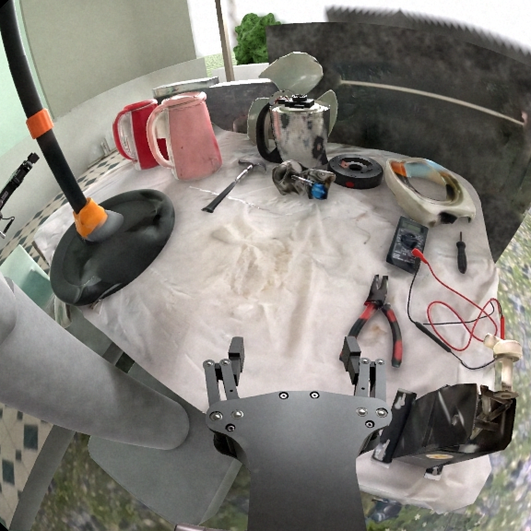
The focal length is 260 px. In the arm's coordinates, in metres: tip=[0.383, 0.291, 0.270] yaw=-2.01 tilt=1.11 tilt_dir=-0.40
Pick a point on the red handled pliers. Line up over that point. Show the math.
Red handled pliers: at (378, 300)
Going straight down, the gripper lands at: (297, 402)
Offset right in the image ≈ 0.138 m
Offset up in the image ≈ 0.152 m
Image right, in the arm's axes = (cos(yaw), sin(yaw)) = (cos(-2.01), sin(-2.01)) = (-0.425, -0.905)
Image up, in the arm's axes = (-sin(yaw), cos(yaw)) = (0.905, -0.425)
Move = offset right × image right + offset up × image up = 0.138 × (-0.425, -0.905) + 0.152 × (0.905, -0.425) = (0.079, -0.189) m
New position = tip + move = (0.383, 0.291) + (0.079, -0.189) = (0.462, 0.102) m
Distance to move = √(0.079² + (-0.189)²) = 0.205 m
Lined up already (within 0.02 m)? 0.205 ≥ 0.02, so no
